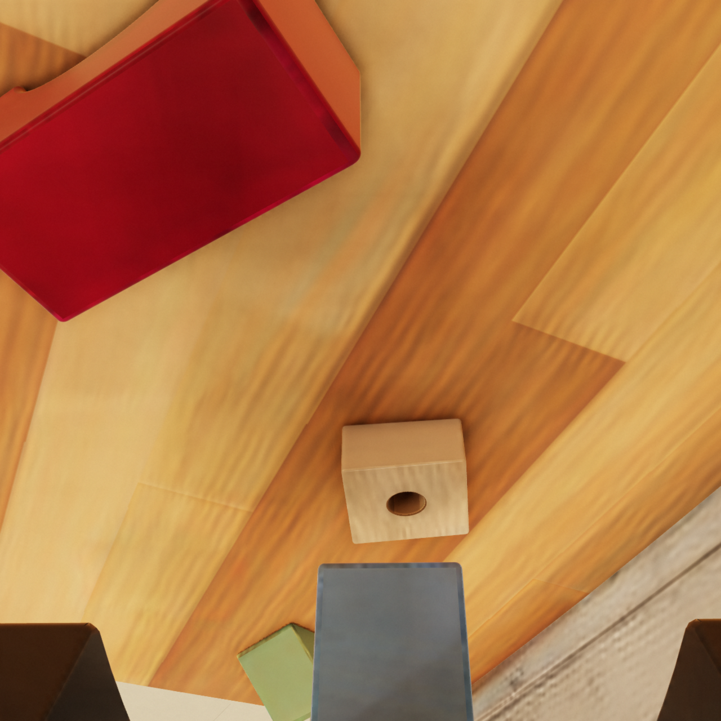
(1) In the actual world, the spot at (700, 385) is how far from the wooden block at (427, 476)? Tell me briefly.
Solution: approx 2.6 inches
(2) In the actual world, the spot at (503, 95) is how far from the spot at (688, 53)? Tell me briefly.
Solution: approx 1.2 inches
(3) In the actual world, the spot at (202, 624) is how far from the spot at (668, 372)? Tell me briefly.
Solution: approx 6.5 inches
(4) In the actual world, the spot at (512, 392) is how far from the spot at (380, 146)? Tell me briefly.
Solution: approx 2.8 inches
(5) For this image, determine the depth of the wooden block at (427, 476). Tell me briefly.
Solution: Approximately 7.6 inches.
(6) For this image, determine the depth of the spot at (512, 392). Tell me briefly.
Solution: I'd estimate 7.6 inches.
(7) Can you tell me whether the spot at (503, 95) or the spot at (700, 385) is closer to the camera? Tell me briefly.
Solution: The spot at (503, 95) is nearer.
